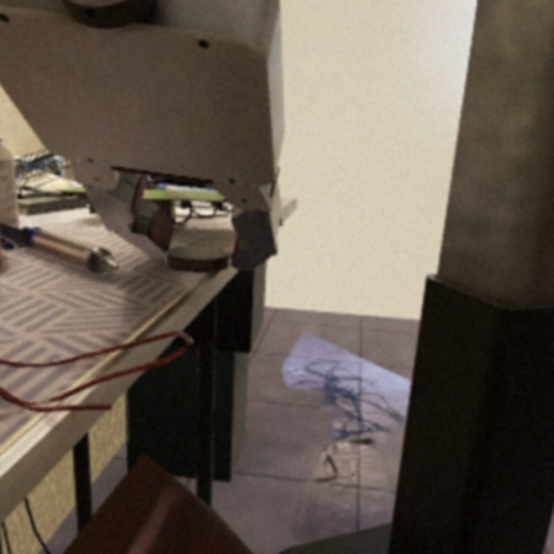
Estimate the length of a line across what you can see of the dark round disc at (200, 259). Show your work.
Actual size ≈ 5.6 cm
Endpoints: (165, 259), (229, 259)
Size in pixels = 229 − 165 = 64 px
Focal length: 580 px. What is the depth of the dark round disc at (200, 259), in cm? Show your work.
Distance = focal length × actual size / size in pixels = 580 × 5.6 / 64 = 50.8 cm
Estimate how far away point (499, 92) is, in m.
0.553
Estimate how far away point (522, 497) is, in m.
0.649
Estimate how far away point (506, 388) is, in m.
0.582
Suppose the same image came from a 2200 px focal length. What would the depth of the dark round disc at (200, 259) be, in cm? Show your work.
Distance = focal length × actual size / size in pixels = 2200 × 5.6 / 64 = 192.5 cm
